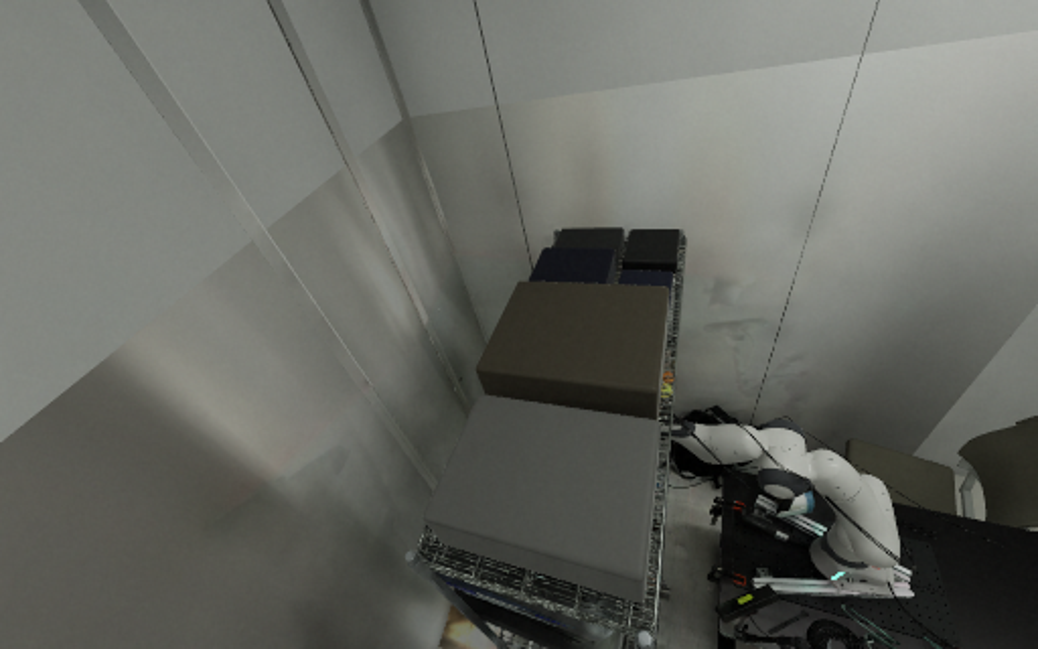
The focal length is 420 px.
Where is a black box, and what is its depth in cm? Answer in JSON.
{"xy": [659, 246], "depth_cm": 153.4}
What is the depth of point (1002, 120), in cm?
120.4
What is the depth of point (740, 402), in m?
2.31
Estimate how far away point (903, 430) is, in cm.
213.8
